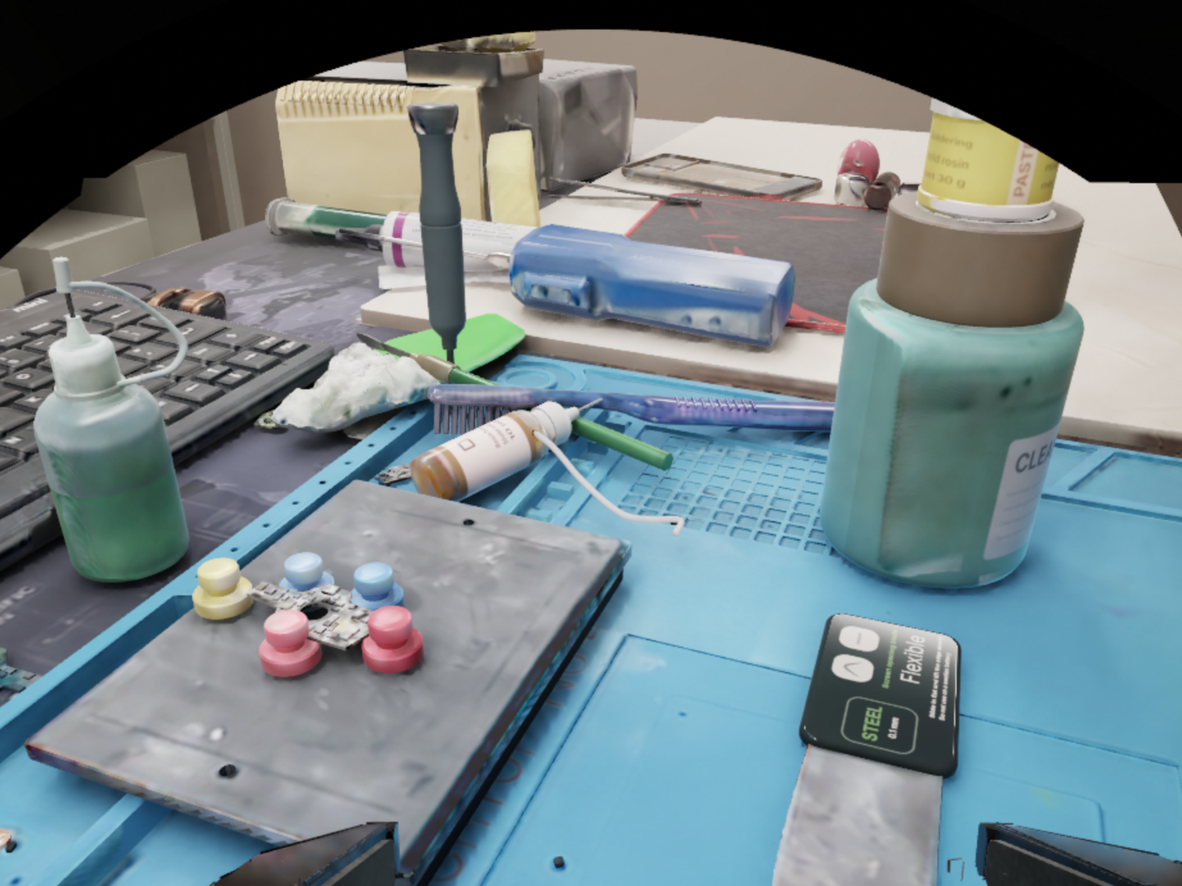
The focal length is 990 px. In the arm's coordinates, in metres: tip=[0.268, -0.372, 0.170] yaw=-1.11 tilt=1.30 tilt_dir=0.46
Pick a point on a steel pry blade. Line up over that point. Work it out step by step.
Steel pry blade: at (867, 750)
Going straight down, the gripper lands: below the picture
Error right in the picture ≈ 0.053 m
Error up in the picture ≈ 0.095 m
Picture right, in the arm's axes = (cos(yaw), sin(yaw)) = (cos(-1.11), sin(-1.11)) = (0.445, -0.896)
Picture up, in the arm's axes = (-sin(yaw), cos(yaw)) = (0.896, 0.445)
Move = error right × picture right + error up × picture up = 0.053 × (0.445, -0.896) + 0.095 × (0.896, 0.445) = (0.109, -0.005) m
Target = tip + move = (0.268, -0.372) + (0.109, -0.005) = (0.377, -0.377) m
Distance to move = √(0.109² + (-0.005)²) = 0.109 m
Lined up before the move (within 0.02 m)? 0.109 ≥ 0.02, so no
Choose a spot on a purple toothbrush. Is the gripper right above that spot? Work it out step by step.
Purple toothbrush: at (681, 407)
Going straight down, the gripper lands: below the picture
Error right in the picture ≈ 0.022 m
Error up in the picture ≈ 0.256 m
Picture right, in the arm's axes = (cos(yaw), sin(yaw)) = (cos(-1.11), sin(-1.11)) = (0.445, -0.896)
Picture up, in the arm's axes = (-sin(yaw), cos(yaw)) = (0.896, 0.445)
Move = error right × picture right + error up × picture up = 0.022 × (0.445, -0.896) + 0.256 × (0.896, 0.445) = (0.239, 0.094) m
Target = tip + move = (0.268, -0.372) + (0.239, 0.094) = (0.507, -0.278) m
Distance to move = √(0.239² + 0.094²) = 0.257 m
Lined up (within 0.02 m)? 0.257 ≥ 0.02, so no
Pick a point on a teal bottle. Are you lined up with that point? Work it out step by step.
Teal bottle: at (980, 442)
Going straight down, the gripper lands: below the picture
Error right in the picture ≈ 0.093 m
Error up in the picture ≈ 0.162 m
Picture right, in the arm's axes = (cos(yaw), sin(yaw)) = (cos(-1.11), sin(-1.11)) = (0.445, -0.896)
Picture up, in the arm's axes = (-sin(yaw), cos(yaw)) = (0.896, 0.445)
Move = error right × picture right + error up × picture up = 0.093 × (0.445, -0.896) + 0.162 × (0.896, 0.445) = (0.187, -0.011) m
Target = tip + move = (0.268, -0.372) + (0.187, -0.011) = (0.455, -0.383) m
Distance to move = √(0.187² + (-0.011)²) = 0.187 m
Lined up (within 0.02 m)? 0.187 ≥ 0.02, so no
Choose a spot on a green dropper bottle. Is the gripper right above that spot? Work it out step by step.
Green dropper bottle: at (90, 451)
Going straight down, the gripper lands: below the picture
Error right in the picture ≈ -0.143 m
Error up in the picture ≈ 0.160 m
Picture right, in the arm's axes = (cos(yaw), sin(yaw)) = (cos(-1.11), sin(-1.11)) = (0.445, -0.896)
Picture up, in the arm's axes = (-sin(yaw), cos(yaw)) = (0.896, 0.445)
Move = error right × picture right + error up × picture up = -0.143 × (0.445, -0.896) + 0.160 × (0.896, 0.445) = (0.080, 0.199) m
Target = tip + move = (0.268, -0.372) + (0.080, 0.199) = (0.348, -0.173) m
Distance to move = √(0.080² + 0.199²) = 0.214 m
Lined up (within 0.02 m)? 0.214 ≥ 0.02, so no
